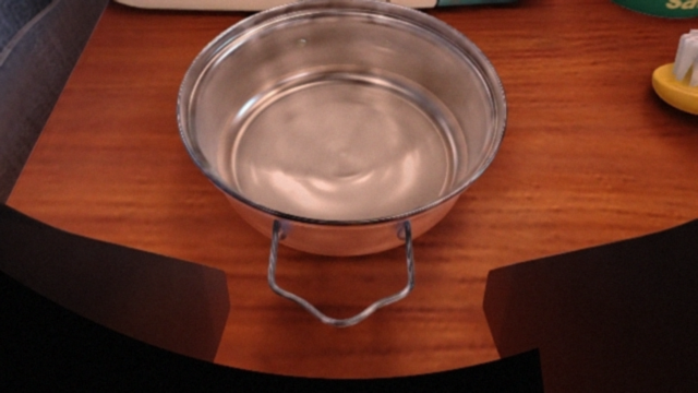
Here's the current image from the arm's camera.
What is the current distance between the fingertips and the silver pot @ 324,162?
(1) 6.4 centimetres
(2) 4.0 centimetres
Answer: 1
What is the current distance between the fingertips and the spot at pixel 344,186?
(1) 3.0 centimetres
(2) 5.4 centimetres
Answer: 2
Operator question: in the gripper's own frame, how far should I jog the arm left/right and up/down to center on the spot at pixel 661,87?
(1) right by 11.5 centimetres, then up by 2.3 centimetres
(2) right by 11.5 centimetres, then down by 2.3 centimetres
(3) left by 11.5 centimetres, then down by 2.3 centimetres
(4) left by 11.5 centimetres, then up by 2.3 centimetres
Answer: 1
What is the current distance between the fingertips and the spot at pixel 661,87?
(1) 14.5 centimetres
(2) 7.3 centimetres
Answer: 1
